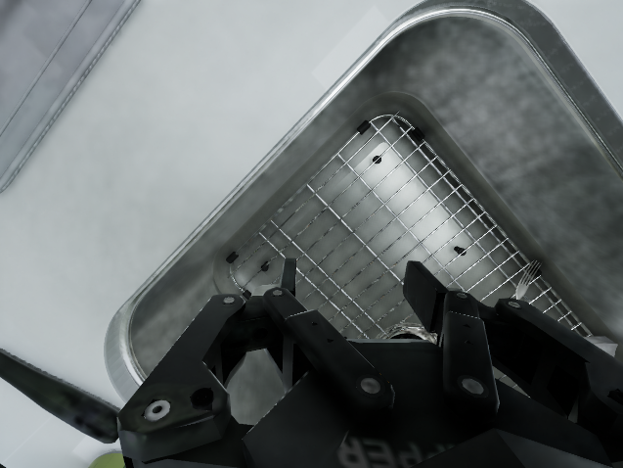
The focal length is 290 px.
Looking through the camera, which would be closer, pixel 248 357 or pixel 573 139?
pixel 573 139

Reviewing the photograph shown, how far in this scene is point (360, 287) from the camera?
484 millimetres

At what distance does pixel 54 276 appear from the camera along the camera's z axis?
22.7cm

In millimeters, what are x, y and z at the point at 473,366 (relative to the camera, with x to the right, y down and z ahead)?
(43, 35, 78)

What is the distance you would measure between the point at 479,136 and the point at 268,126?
0.842ft

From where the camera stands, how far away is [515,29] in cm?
19.9

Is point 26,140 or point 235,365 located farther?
point 26,140

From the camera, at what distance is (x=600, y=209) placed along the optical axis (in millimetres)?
264

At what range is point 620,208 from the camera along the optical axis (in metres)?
0.244

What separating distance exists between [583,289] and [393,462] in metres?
0.505

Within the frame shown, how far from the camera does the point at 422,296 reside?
0.471 feet

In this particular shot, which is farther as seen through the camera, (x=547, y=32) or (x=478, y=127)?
(x=478, y=127)

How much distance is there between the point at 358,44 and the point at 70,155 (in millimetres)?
209

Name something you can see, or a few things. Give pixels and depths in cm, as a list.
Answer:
- fork (519, 294): 44.6 cm
- metal sink grid (418, 131): 39.9 cm

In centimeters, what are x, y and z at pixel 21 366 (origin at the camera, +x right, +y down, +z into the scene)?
(-23.6, 10.8, 23.8)

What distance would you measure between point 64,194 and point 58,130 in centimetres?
4.4

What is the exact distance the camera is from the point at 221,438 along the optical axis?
6.9 cm

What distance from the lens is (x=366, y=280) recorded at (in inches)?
18.95
